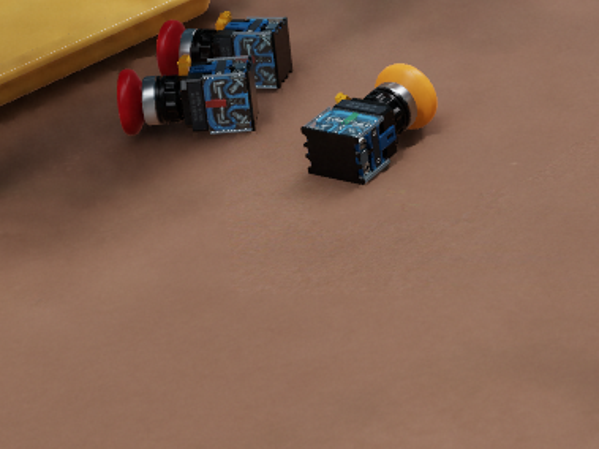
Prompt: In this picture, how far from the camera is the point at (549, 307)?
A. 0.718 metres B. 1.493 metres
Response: A.

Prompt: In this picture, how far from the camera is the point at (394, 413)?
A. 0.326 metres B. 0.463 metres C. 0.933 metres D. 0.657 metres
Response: D.

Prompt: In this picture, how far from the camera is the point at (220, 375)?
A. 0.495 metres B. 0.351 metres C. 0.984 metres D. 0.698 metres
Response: D.

